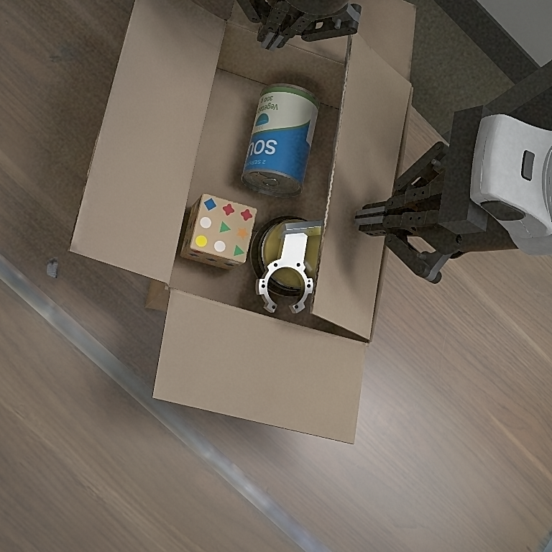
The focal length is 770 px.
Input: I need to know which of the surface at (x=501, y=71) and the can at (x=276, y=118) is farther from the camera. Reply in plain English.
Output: That would be the surface at (x=501, y=71).
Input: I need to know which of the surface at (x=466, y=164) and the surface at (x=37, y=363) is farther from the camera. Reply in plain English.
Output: That would be the surface at (x=37, y=363).
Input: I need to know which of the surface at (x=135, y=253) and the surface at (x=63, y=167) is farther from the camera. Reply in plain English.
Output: That would be the surface at (x=63, y=167).
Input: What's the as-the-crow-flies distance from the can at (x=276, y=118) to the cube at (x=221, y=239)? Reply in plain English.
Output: 14.4 centimeters
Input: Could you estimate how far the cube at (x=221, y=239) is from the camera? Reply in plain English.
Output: Somewhere near 75.9 centimeters.
